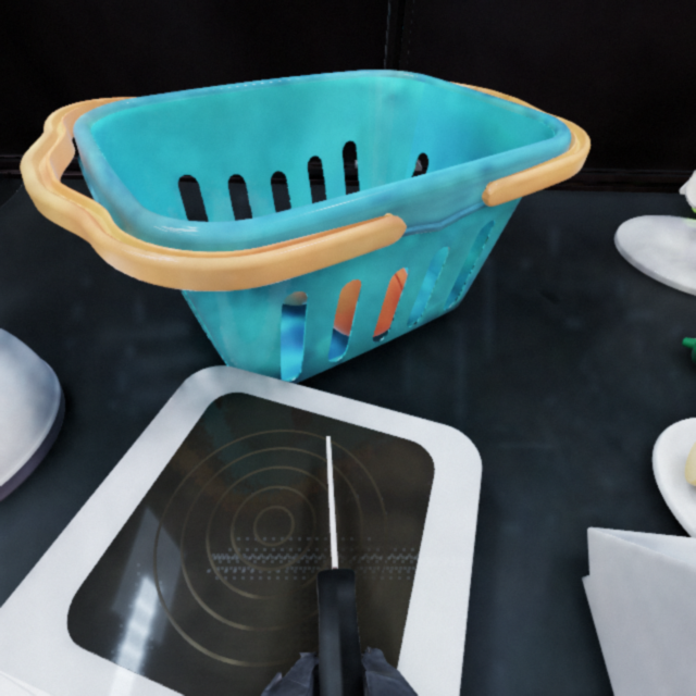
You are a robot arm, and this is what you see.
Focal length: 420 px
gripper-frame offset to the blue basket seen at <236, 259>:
left: 3.4 centimetres, up: 11.0 centimetres, forward: 3.9 centimetres
